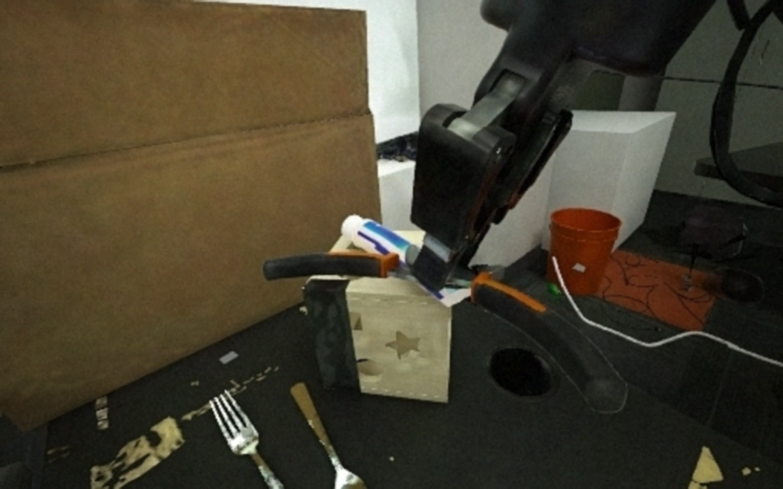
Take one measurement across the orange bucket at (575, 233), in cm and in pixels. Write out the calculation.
True size ≈ 46.0 cm
Edges: (575, 294), (587, 209)
Apparent size = √((587 - 575)² + (294 - 209)²) = 86 px
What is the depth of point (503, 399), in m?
0.352
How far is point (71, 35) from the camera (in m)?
0.277
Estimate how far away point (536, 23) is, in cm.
10.4
